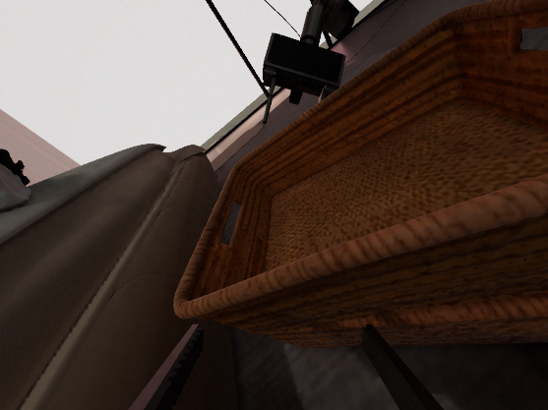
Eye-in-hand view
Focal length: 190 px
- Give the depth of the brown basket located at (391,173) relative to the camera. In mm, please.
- 271 mm
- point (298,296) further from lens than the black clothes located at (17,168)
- no
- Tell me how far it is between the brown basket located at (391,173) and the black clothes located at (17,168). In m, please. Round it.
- 0.64 m
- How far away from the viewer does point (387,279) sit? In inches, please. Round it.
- 5 in
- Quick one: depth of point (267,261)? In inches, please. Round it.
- 12 in
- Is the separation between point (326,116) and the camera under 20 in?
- yes
